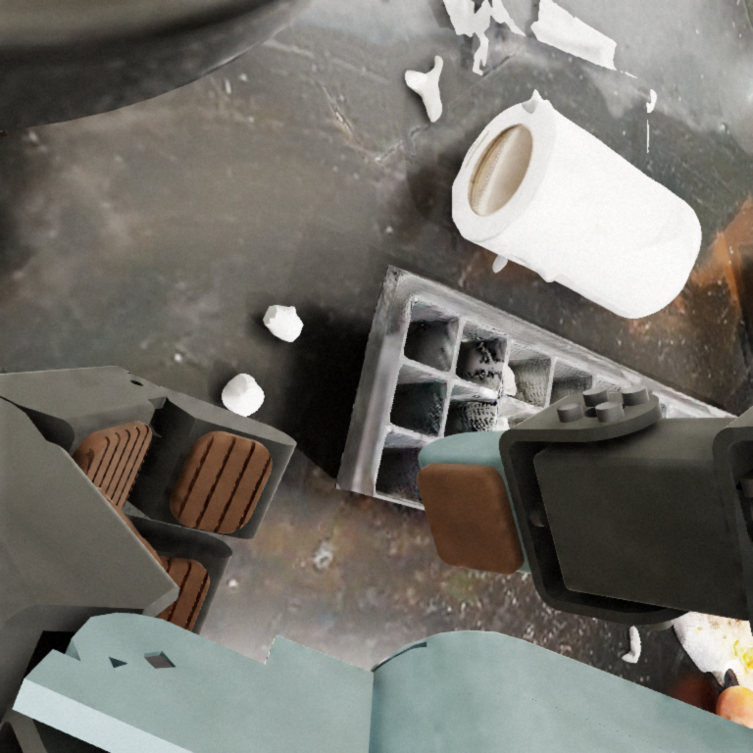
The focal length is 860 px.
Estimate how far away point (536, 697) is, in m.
0.069
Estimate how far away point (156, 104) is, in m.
0.321
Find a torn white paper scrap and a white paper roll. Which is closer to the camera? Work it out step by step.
Torn white paper scrap: at (576, 38), depth ≈ 45.5 cm
White paper roll: at (618, 244), depth ≈ 38.0 cm
Depths: 38.0 < 45.5
Closer to the camera: white paper roll
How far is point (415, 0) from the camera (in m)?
0.399
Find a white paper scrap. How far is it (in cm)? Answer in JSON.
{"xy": [434, 111], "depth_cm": 39.5}
